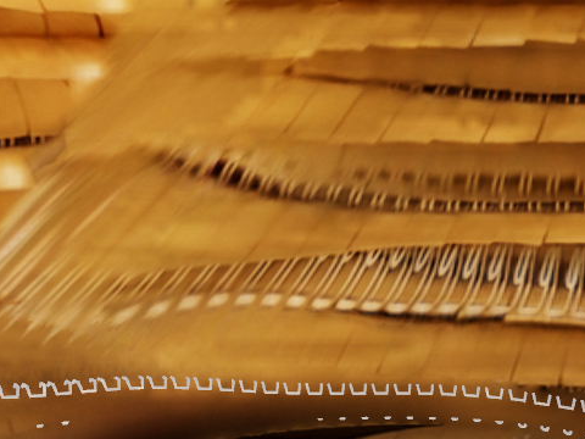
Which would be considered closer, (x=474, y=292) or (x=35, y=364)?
(x=35, y=364)

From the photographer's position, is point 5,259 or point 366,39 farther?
point 366,39

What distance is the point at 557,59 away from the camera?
276 mm

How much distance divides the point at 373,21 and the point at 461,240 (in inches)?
3.24

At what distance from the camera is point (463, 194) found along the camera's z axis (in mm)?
285

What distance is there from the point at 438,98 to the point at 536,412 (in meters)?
0.122

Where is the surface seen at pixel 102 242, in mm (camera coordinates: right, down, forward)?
(-62, 7, 270)

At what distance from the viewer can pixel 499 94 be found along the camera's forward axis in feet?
0.920

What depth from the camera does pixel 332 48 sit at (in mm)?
282

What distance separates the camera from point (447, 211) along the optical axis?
0.943 feet

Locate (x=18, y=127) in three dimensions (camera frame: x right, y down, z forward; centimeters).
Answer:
(-8.4, -2.8, 25.3)

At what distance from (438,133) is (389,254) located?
46mm

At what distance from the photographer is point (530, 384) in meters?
0.301

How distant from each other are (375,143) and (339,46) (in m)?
0.035

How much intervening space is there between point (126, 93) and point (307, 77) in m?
0.061

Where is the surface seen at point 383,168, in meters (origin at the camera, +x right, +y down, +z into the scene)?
(0.032, -0.018, 0.287)

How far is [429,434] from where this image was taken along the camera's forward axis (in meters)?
0.323

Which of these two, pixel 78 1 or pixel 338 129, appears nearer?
pixel 78 1

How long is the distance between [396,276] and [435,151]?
47 mm

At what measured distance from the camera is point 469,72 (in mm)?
281

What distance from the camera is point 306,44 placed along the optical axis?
28.0cm
